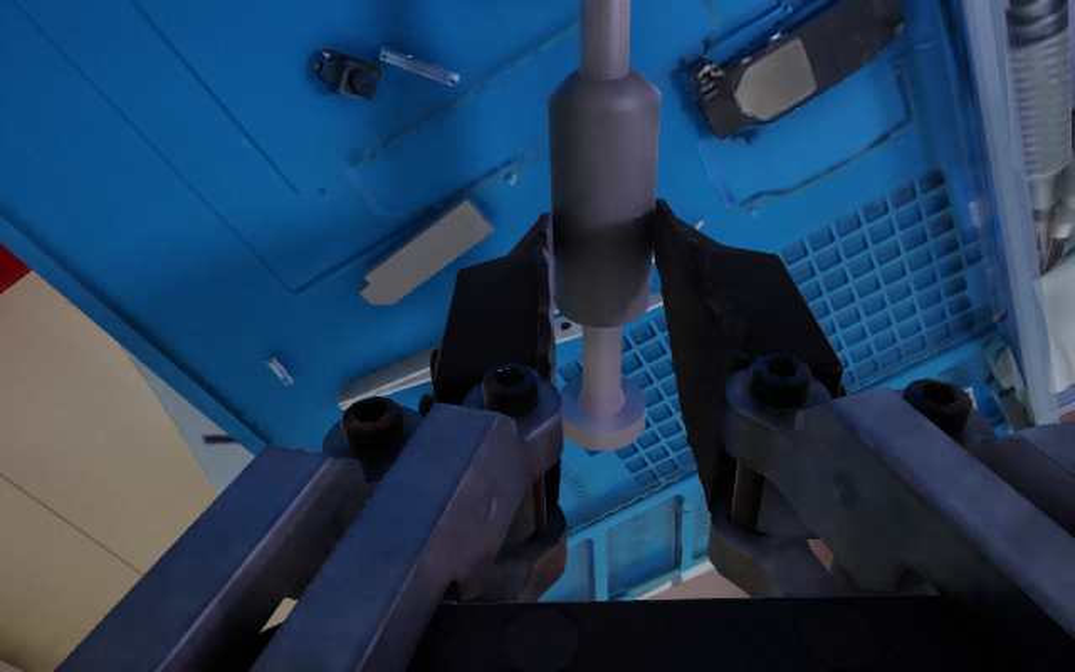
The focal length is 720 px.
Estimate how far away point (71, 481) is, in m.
0.749
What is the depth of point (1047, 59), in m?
0.151
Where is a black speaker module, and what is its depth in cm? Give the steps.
Pixel: (845, 27)
Edge pixels: (698, 108), (899, 9)
Size in pixels = √((899 − 698)² + (108 − 9)²) = 224 px
True size ≈ 4.9 cm
Depth = focal length × true size / size in pixels = 720 × 4.9 / 224 = 15.8 cm
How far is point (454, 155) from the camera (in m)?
0.173
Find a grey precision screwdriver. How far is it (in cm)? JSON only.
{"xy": [605, 98], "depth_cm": 10.7}
